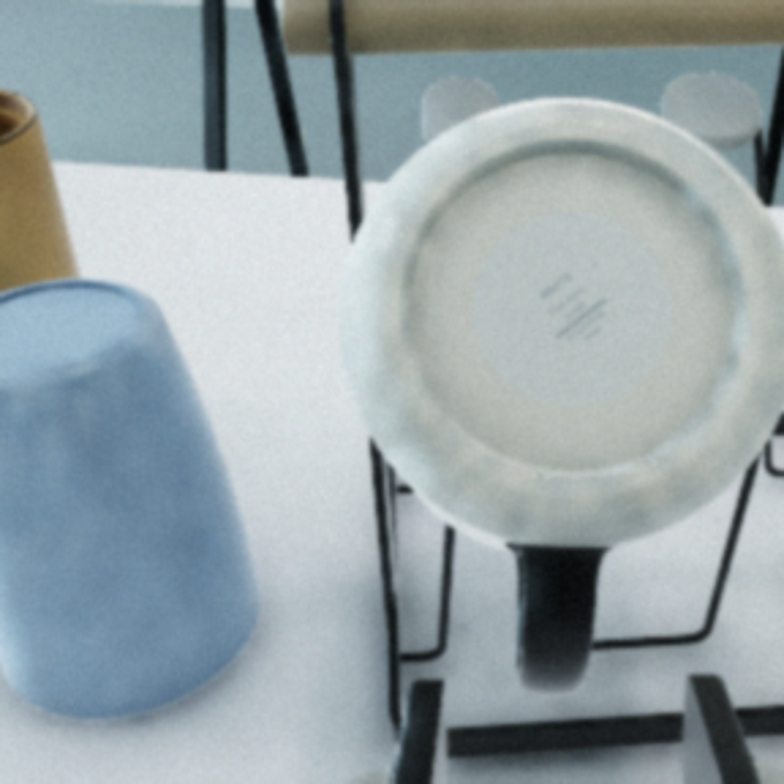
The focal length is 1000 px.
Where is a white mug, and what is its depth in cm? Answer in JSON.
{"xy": [564, 406], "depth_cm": 18.2}
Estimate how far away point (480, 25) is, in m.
0.22
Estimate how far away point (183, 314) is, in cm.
47.9
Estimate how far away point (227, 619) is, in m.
0.29
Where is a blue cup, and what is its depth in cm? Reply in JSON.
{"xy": [20, 401], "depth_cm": 23.4}
